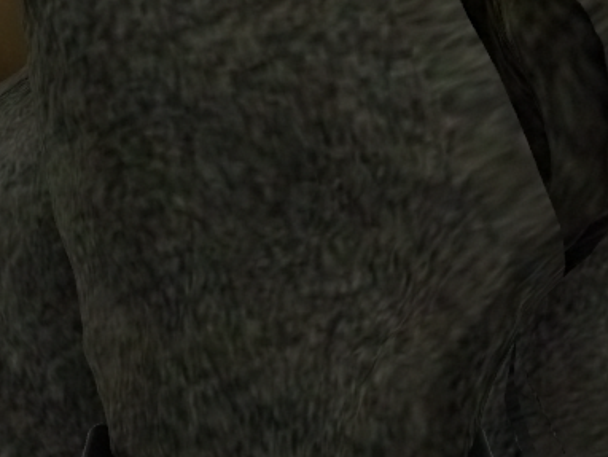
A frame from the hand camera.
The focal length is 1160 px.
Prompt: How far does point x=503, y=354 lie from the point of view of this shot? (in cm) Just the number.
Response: 18.0

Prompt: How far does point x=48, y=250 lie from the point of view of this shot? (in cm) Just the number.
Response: 20.9

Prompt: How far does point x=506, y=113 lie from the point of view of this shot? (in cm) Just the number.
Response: 17.0

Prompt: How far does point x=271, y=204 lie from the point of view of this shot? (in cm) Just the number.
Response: 15.9

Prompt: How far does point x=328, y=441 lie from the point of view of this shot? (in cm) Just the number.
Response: 15.9

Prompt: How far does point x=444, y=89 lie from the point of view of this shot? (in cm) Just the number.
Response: 16.6

